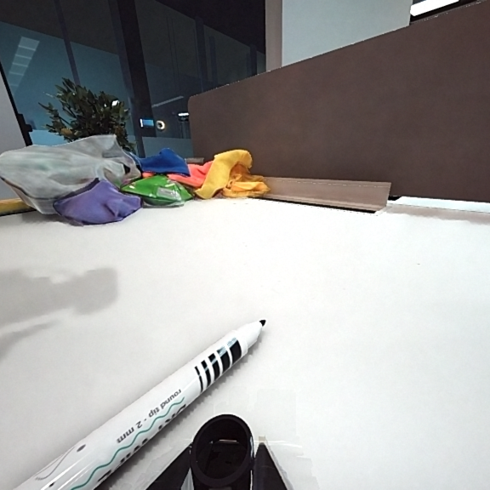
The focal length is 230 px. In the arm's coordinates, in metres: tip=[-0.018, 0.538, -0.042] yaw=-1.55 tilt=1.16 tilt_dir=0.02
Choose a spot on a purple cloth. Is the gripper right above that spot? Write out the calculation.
Purple cloth: pixel (110, 204)
Spot straight below the gripper: below the picture
Error right in the picture ≈ -0.259 m
Error up in the picture ≈ 0.365 m
Picture right, in the arm's axes = (cos(yaw), sin(yaw)) = (cos(-1.55), sin(-1.55)) = (0.021, -1.000)
Picture up, in the arm's axes = (-sin(yaw), cos(yaw)) = (1.000, 0.021)
Move = error right × picture right + error up × picture up = -0.259 × (0.021, -1.000) + 0.365 × (1.000, 0.021) = (0.360, 0.267) m
Target = tip + move = (-0.018, 0.538) + (0.360, 0.267) = (0.342, 0.805) m
Length of the move = √(0.360² + 0.267²) = 0.448 m
Lined up (within 0.02 m)? 0.448 ≥ 0.02, so no
